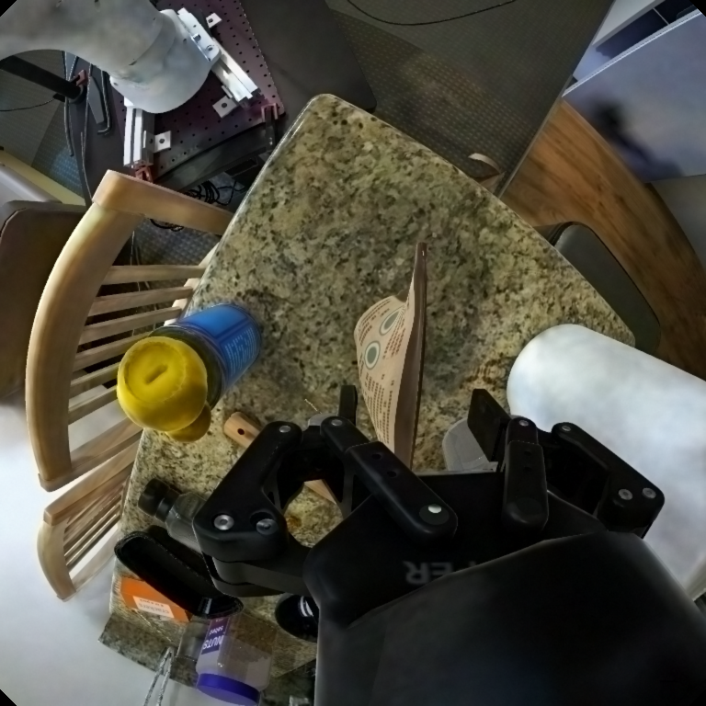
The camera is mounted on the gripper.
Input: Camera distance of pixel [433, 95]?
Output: About 104.6 centimeters.
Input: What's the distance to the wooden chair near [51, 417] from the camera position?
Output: The wooden chair near [51, 417] sits about 31.8 centimeters away.
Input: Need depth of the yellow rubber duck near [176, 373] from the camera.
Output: I'd say 18.4 centimeters.
